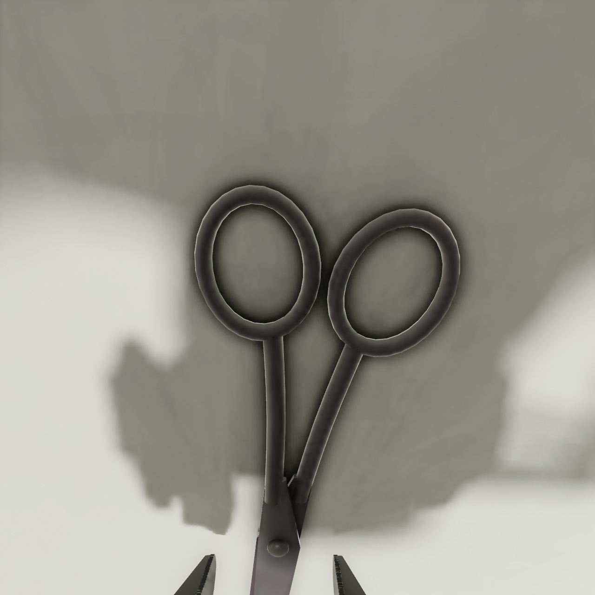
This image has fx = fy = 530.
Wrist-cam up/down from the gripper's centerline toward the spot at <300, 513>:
up
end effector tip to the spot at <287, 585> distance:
1.8 centimeters
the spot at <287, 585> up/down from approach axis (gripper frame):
down by 1.5 centimeters
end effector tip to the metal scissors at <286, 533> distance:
0.8 centimeters
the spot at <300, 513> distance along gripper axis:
0.6 centimeters
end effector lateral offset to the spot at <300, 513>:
right by 0.7 centimeters
